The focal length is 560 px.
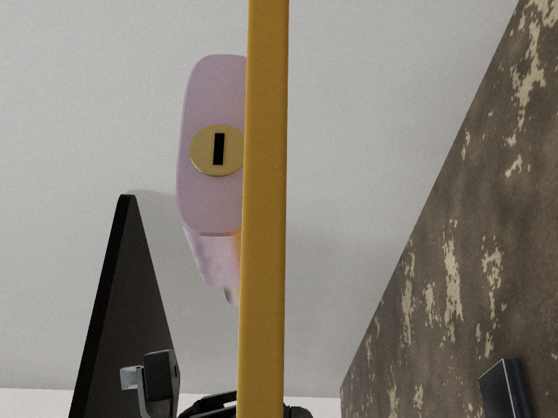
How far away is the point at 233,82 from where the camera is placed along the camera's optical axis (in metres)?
0.149

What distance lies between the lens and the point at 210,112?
5.73 inches

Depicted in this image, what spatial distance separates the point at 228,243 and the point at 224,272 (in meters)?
0.023

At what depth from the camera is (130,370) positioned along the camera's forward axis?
535 millimetres

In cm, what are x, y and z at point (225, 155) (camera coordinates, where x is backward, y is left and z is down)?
(-13.9, 1.3, -1.3)

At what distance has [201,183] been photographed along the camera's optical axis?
13.7 centimetres

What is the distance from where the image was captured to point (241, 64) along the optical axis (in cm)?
15.2

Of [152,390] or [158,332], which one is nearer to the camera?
[152,390]

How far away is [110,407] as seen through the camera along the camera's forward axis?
0.870 meters

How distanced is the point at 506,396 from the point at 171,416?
36.5 cm

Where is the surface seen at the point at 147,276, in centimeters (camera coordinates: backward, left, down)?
(-112.7, 26.4, 13.5)

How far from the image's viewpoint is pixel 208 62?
0.152 meters

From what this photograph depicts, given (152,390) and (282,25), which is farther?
(152,390)

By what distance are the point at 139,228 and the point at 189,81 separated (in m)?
0.913

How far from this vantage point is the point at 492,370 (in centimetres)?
62.4

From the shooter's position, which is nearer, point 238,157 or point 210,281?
point 238,157

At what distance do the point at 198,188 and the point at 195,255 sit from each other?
22 millimetres
